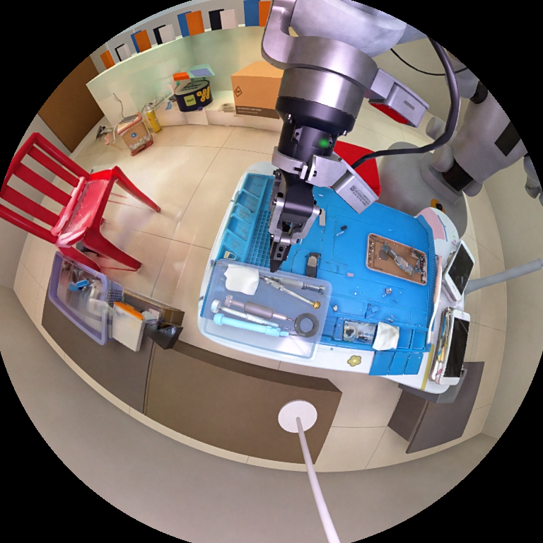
Q: In this picture, how far from the camera is the red plastic chair located at [96, 186] in cm? Use a full sentence.
A: The camera is separated from the red plastic chair located at [96, 186] by 47.9 cm.
Q: I want to know how far the woven box located at [136, 139] is from the light blue screwdriver located at [253, 327]. (in cm) Reply in plain English.
A: Straight-line distance, the woven box located at [136, 139] to the light blue screwdriver located at [253, 327]: 141.9 cm.
Q: Camera-to-spot at pixel [247, 358] range in cm? Use a full sentence.
A: From where the picture was taken, the spot at pixel [247, 358] is about 69.1 cm away.
Q: How far off is the spot at pixel [377, 110] from whoever took this picture in cm? Use a full sentence.
A: From the viewpoint of this photo, the spot at pixel [377, 110] is 115.1 cm away.
Q: Say whether the white box located at [133, 334] is located less than 30 cm from the camera that shot this.
A: Nope.
Q: How far does the dark grey tape roll located at [298, 320] sit from the purple basket located at [80, 301] in cm? Use a full sentence.
A: The 3D distance between the purple basket located at [80, 301] and the dark grey tape roll located at [298, 320] comes to 77.9 cm.
